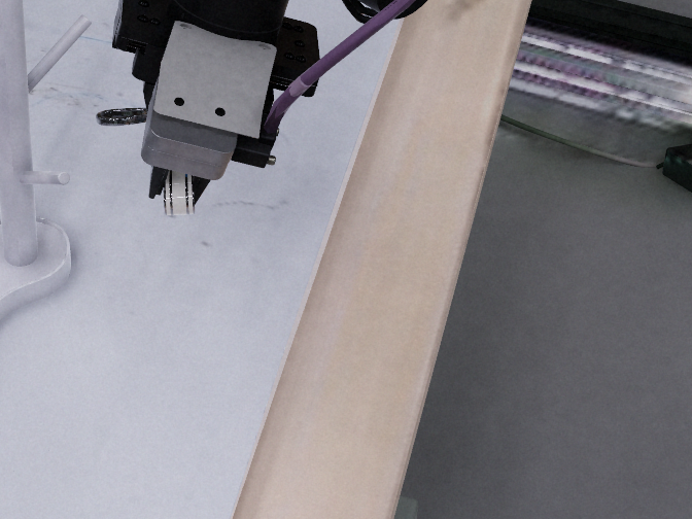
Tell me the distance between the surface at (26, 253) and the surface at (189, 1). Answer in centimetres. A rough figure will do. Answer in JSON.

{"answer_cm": 25}

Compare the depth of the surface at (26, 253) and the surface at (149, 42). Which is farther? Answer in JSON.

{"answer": "surface at (26, 253)"}

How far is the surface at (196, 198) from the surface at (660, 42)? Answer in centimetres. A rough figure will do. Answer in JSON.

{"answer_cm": 131}

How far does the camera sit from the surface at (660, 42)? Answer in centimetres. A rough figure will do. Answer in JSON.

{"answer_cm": 238}

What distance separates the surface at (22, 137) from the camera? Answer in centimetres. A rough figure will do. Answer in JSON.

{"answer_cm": 121}

